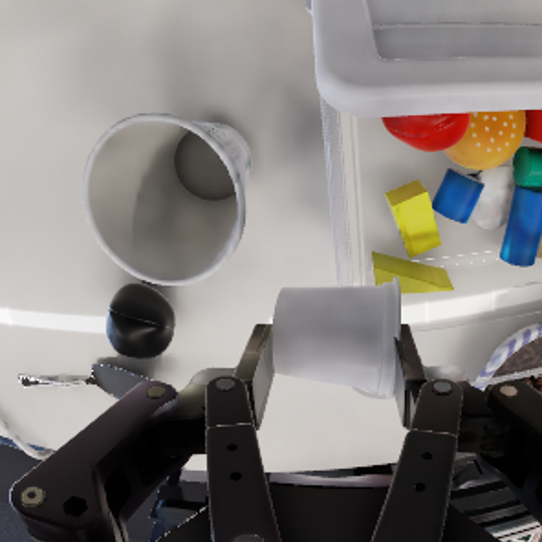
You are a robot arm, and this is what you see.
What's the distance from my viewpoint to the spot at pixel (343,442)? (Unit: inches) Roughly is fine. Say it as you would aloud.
Sixteen inches.
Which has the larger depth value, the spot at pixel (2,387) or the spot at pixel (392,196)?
The spot at pixel (2,387).
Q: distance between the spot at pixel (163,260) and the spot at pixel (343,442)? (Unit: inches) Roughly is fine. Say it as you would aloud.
Eleven inches.
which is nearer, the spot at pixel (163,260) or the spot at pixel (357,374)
The spot at pixel (357,374).
